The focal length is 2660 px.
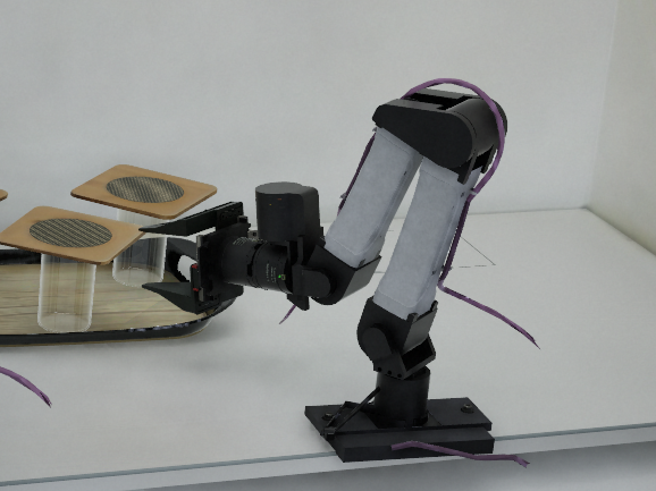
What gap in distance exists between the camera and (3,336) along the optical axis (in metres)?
3.22

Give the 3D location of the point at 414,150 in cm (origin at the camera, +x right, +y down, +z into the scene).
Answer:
(9.7, -10.7, 299.1)

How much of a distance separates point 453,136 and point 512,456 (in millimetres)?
375

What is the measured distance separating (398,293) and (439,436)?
0.588 ft

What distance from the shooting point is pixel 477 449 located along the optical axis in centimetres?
309.3

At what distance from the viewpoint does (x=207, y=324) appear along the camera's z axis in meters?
3.35

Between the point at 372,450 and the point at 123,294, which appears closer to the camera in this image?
the point at 372,450

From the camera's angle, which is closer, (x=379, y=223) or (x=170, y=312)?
(x=379, y=223)

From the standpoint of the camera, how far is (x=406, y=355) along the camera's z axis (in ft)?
10.19

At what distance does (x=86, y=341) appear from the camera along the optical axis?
327.6 cm

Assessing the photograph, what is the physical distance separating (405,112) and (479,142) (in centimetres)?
8.9

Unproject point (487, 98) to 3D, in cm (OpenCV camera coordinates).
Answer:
(17.8, -16.5, 297.0)

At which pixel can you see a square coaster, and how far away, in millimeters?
[133, 194], 3427 millimeters

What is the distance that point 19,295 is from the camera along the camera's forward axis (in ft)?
11.12

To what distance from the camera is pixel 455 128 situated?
9.628ft

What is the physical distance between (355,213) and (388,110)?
14.5 centimetres

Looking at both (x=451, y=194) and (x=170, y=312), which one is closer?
(x=451, y=194)

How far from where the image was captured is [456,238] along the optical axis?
3030 millimetres
